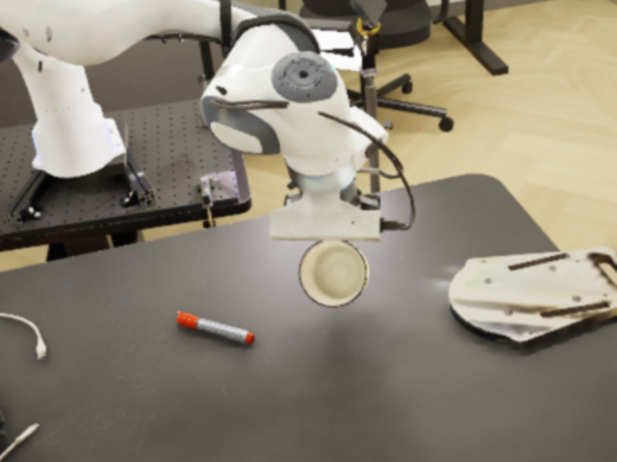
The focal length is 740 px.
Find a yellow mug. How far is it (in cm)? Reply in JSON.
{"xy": [329, 284], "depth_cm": 110.0}
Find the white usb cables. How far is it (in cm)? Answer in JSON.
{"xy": [42, 352], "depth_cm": 111.4}
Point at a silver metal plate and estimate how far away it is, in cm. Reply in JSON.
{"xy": [492, 304], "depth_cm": 106.7}
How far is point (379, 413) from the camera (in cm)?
95.5
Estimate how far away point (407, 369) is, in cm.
101.0
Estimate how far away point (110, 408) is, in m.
1.02
